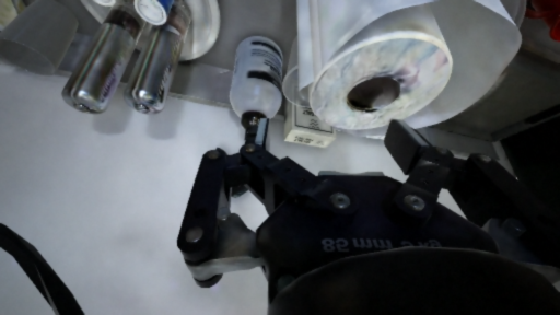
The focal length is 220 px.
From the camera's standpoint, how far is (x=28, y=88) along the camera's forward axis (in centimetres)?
38.2

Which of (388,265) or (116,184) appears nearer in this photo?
(388,265)

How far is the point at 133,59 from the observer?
1.463 ft

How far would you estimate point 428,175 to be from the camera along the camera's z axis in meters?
0.091

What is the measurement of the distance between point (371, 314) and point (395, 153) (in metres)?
0.128

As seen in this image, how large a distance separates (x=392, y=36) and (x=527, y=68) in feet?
2.010

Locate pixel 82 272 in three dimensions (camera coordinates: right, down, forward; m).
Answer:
(-0.278, 0.163, 0.305)

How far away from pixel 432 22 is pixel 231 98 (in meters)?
0.322

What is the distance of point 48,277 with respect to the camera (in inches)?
2.67

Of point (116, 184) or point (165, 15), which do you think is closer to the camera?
point (165, 15)

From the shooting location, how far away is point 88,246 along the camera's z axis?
318 millimetres

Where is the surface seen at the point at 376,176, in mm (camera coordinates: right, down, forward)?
(45, 9, 100)

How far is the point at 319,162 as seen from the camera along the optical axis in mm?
502

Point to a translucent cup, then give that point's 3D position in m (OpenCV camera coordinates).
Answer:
[47, 48], at (-0.376, -0.176, 0.350)

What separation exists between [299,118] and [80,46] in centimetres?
45.1

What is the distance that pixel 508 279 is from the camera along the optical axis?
3.8 centimetres

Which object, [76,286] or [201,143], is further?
[201,143]

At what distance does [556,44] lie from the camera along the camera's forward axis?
435mm

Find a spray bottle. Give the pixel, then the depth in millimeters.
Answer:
[245, 100], 379 millimeters
